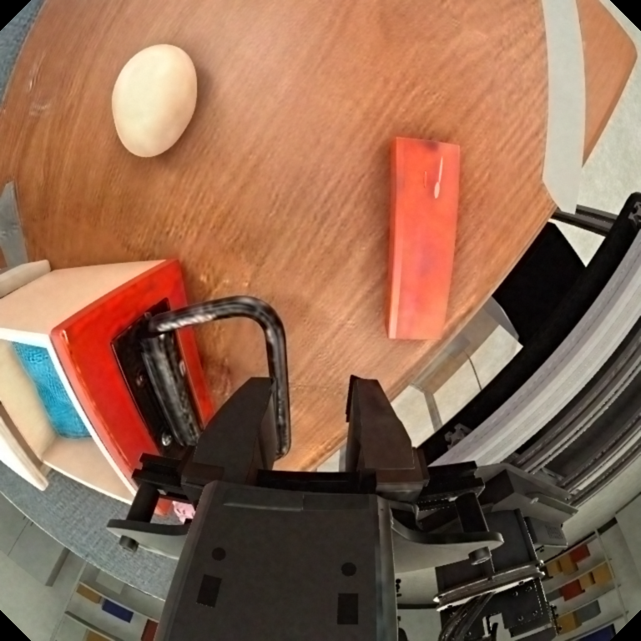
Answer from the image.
What is the Euclidean distance between the red box located at (431, 205) and pixel (364, 305)? Answer: 6.1 centimetres.
Tell me if pixel (123, 472) is nearer to the camera than 20 centimetres. Answer: Yes.
What's the distance between pixel (302, 386) and the beige egg located at (160, 86)? Answer: 17.3 centimetres.
Which one's nearer, the beige egg located at (160, 86) or pixel (302, 386)? Answer: The beige egg located at (160, 86).
camera distance: pixel (491, 193) less than pixel (178, 447)? Answer: Yes.
Say which is more distant from the camera: the red box located at (431, 205) or pixel (364, 305). Answer: Pixel (364, 305).
I'd like to know which is nearer the camera: pixel (496, 396) or pixel (216, 325). Answer: Pixel (216, 325).
